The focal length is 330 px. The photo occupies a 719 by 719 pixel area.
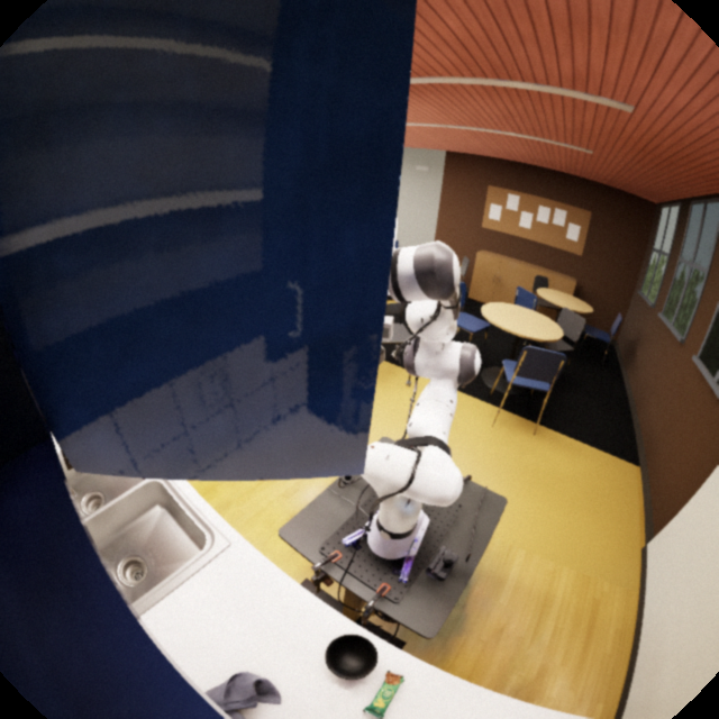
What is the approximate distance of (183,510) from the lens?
0.894 m

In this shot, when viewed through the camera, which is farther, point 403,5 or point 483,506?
point 483,506

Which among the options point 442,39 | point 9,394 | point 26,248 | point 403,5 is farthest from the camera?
point 442,39

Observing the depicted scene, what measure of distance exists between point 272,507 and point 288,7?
2151 millimetres

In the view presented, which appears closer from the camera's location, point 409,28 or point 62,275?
point 409,28

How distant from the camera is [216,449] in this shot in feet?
1.157

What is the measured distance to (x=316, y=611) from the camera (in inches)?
26.51

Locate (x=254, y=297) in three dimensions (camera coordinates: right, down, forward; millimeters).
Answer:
(-91, -54, 272)

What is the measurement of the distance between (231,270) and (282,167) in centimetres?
9.4

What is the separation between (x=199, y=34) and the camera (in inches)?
5.61

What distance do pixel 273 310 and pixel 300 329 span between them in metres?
0.031

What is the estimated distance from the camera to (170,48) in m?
0.143

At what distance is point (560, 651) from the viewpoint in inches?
40.29

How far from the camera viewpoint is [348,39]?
0.559 ft

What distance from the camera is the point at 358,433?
37.7 centimetres

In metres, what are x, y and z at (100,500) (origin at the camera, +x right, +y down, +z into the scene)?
(-1.067, 0.581, 0.967)

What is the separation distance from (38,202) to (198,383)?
251 millimetres
